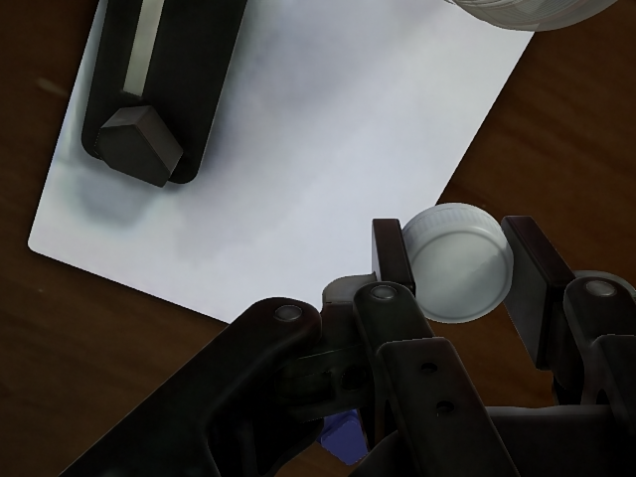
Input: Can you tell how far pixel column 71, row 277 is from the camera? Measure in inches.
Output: approximately 15.5in
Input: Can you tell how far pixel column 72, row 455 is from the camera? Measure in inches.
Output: approximately 17.9in
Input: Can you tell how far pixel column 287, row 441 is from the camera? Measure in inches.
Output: approximately 4.8in
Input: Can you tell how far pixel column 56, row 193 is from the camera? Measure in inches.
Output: approximately 14.3in
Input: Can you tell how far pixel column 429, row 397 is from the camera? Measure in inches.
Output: approximately 3.6in
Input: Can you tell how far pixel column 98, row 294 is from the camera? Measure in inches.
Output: approximately 15.7in
